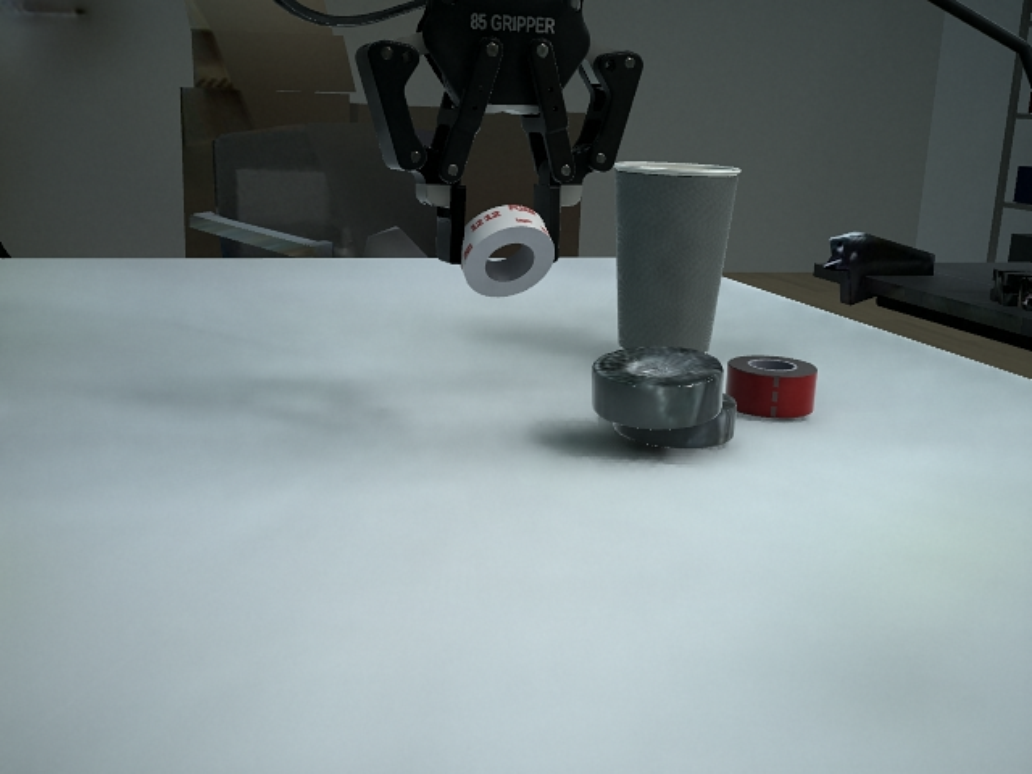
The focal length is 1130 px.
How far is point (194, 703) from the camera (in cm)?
32.9
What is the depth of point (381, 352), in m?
0.793
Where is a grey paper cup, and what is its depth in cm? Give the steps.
Position in the image: (666, 199)
Opposite edges: (616, 254), (723, 259)
Size in pixels = sqrt((723 - 616)**2 + (259 - 254)**2) = 107 px
Real size ~ 7.3 cm
Distance from the camera = focal length * real size / size in pixels = 1130 * 7.3 / 107 = 77.1 cm
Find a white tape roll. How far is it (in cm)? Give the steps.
Position in the image: (500, 233)
Opposite edges: (463, 271), (546, 230)
Size in pixels = sqrt((546 - 463)**2 + (271 - 230)**2) = 93 px
Real size ~ 4.5 cm
Distance from the camera = focal length * real size / size in pixels = 1130 * 4.5 / 93 = 54.7 cm
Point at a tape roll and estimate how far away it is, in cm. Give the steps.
Position in the image: (781, 394)
Opposite edges: (725, 383), (815, 390)
Size in pixels = sqrt((815 - 725)**2 + (390 - 383)**2) = 90 px
Real size ~ 5.2 cm
Distance from the camera = focal length * real size / size in pixels = 1130 * 5.2 / 90 = 65.3 cm
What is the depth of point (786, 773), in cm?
30.6
